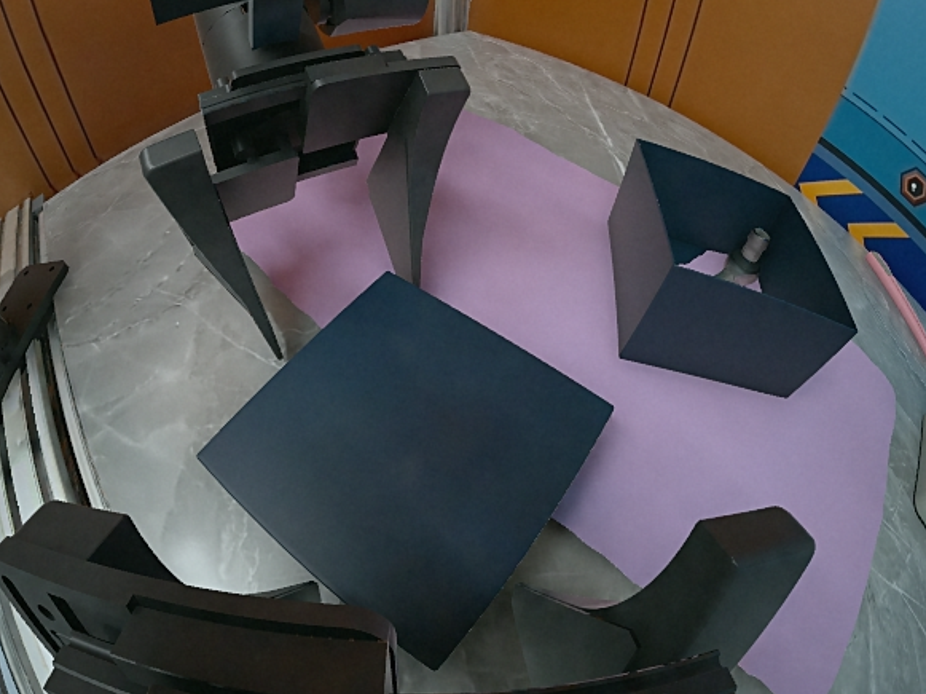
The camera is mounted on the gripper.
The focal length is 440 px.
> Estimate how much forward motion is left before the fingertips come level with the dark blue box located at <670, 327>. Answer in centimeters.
7.8 centimeters
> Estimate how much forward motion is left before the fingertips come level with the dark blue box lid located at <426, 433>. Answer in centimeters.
4.2 centimeters
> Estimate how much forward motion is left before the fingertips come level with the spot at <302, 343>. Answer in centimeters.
11.1 centimeters
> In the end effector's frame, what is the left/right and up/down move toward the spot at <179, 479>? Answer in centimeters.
left 11.7 centimeters, up 1.4 centimeters
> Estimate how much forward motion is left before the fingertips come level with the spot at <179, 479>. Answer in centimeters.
4.7 centimeters
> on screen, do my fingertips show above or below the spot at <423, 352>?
below
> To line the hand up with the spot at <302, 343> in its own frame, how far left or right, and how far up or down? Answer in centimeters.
left 6.3 centimeters, up 6.2 centimeters
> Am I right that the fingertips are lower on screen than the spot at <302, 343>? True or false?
true
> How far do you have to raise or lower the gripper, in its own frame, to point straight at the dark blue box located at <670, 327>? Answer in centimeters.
up 8.2 centimeters
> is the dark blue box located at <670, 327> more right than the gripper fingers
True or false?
true
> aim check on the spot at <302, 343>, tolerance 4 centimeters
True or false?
false
